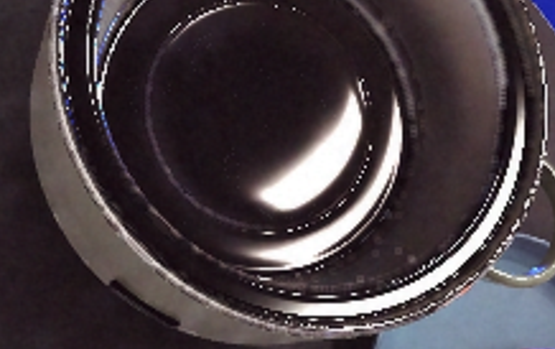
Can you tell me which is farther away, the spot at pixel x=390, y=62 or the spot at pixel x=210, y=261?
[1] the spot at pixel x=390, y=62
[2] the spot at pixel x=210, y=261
1

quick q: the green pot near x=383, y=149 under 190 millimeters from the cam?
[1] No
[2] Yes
1

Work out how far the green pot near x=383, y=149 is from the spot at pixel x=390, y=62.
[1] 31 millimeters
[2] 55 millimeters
2

